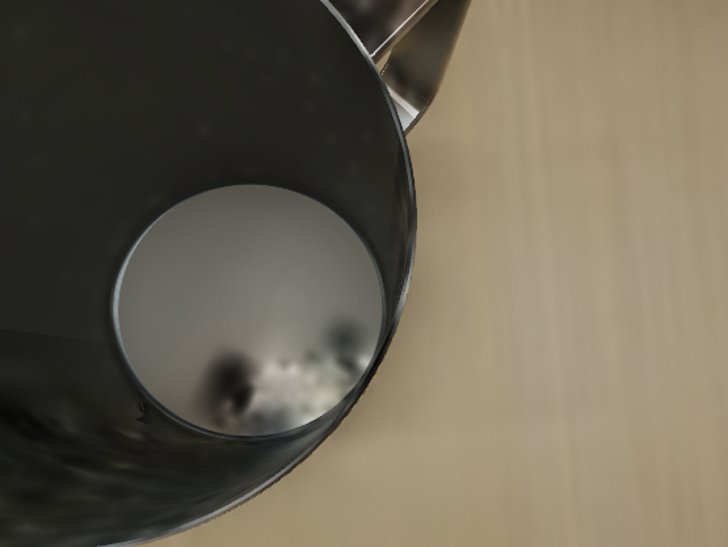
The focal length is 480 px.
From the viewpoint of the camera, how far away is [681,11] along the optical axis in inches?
5.80

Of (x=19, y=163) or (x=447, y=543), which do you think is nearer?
(x=19, y=163)

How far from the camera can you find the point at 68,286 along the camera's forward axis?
0.359ft

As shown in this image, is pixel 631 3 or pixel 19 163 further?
pixel 631 3

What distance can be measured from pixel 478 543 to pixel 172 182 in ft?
0.392

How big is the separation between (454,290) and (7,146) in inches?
3.69

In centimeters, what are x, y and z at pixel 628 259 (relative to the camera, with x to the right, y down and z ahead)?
(7.9, -0.3, 13.1)

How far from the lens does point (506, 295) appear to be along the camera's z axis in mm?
129

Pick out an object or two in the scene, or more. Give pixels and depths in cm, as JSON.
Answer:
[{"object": "silver metal pot", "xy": [15, 273], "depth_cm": 9.3}]

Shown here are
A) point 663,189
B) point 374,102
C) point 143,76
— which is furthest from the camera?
point 663,189

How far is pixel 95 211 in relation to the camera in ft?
0.367

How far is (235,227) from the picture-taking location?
0.131m

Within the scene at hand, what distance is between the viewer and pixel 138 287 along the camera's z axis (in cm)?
12.8

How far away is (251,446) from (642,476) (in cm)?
10.7

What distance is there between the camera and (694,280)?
0.130m

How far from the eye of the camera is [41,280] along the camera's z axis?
10.0 centimetres

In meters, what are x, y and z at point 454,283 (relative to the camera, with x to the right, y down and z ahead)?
(0.026, 0.004, 0.130)
